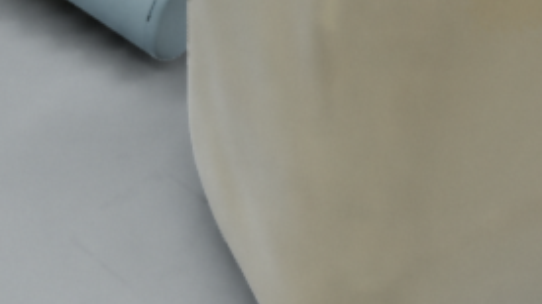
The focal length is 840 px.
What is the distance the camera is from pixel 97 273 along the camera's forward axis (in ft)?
0.599

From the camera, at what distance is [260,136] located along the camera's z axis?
14.1 cm

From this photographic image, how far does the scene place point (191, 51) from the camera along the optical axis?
0.169 meters

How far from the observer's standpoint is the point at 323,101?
0.118 metres

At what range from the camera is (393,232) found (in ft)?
0.419

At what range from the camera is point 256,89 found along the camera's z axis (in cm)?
13.8

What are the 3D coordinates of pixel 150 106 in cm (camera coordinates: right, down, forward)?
(-3.3, -1.2, 22.6)

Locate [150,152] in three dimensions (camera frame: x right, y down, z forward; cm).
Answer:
(-3.1, 0.0, 21.3)

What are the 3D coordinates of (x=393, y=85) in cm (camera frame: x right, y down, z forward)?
(1.6, -0.9, 11.0)

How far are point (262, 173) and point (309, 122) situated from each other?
0.024 metres

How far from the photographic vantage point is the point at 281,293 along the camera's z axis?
6.00 inches

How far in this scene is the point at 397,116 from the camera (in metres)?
0.113

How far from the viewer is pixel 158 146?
21.5cm
